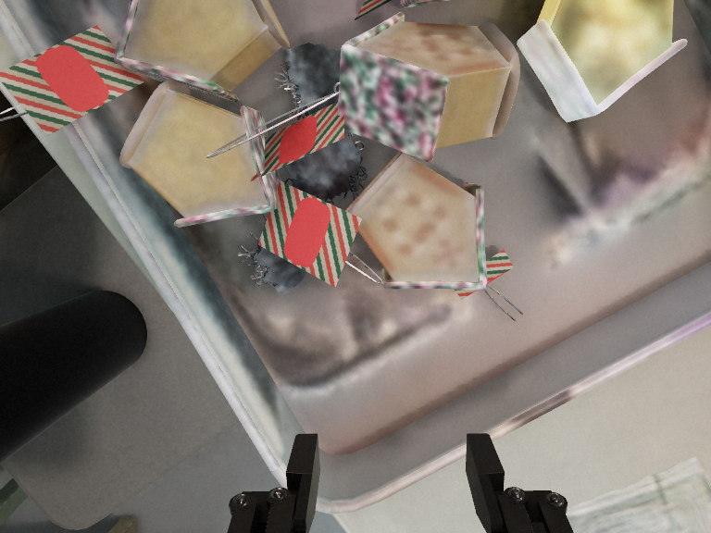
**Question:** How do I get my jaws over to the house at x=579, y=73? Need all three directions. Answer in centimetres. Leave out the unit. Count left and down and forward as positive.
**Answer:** (-9.3, -12.3, +13.0)

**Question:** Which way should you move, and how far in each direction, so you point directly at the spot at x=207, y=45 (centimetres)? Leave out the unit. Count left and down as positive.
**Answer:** (+8.8, -13.6)

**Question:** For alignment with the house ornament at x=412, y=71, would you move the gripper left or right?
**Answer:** right

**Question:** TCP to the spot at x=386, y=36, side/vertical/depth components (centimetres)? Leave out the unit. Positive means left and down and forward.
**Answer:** (+0.0, -13.9, +13.1)

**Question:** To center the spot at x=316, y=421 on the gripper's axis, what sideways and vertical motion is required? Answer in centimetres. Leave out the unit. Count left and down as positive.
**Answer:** (+4.0, +8.2)

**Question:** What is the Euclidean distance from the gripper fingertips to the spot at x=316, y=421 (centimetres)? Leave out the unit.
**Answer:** 16.6

